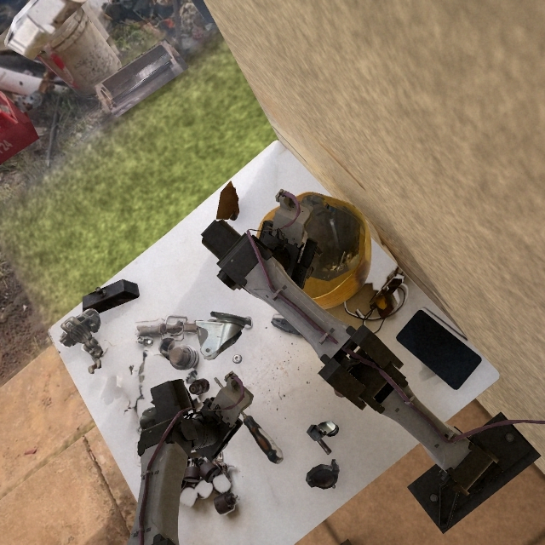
Prompt: How far would I have to move to get from the large metal bracket at (214, 335) to the grey metal fitting at (81, 322) in a straight line? Answer in meters. Digits only.
Response: 0.37

Prompt: How far would I have to move to get from the black tablet at (421, 336) to the spot at pixel (450, 386) in a straight line? Answer in meters. Digits only.
Response: 0.11

Prompt: How far would I have to move to get from the spot at pixel (203, 382) to the black wedge block at (119, 295) in a straight line? Answer in meters. Digits only.
Response: 0.31

Prompt: How far would I have to move to get from the spot at pixel (83, 330) to the spot at pixel (178, 503) in a straight line? Answer in meters. Digits only.
Response: 0.61

Prompt: How far would I have to move to get from the spot at pixel (267, 272) to the spot at pixel (306, 309) in a straight line? Answer in meters. Digits only.
Response: 0.08

Prompt: Which sits further from the lens, the grey metal fitting at (81, 322) or the black tablet at (421, 336)?
Response: grey metal fitting

